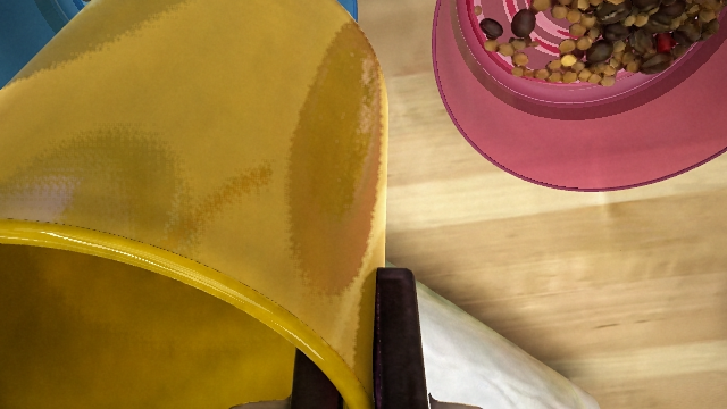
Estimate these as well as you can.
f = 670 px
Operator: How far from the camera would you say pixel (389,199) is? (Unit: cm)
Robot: 29.7cm.
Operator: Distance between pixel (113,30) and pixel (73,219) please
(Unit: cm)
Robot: 5.3cm.
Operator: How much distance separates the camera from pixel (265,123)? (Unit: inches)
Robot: 4.1in.
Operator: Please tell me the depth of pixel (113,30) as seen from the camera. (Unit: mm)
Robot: 117mm.
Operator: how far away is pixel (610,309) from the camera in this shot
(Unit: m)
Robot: 0.341m.
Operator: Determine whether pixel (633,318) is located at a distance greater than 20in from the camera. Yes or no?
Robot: No.
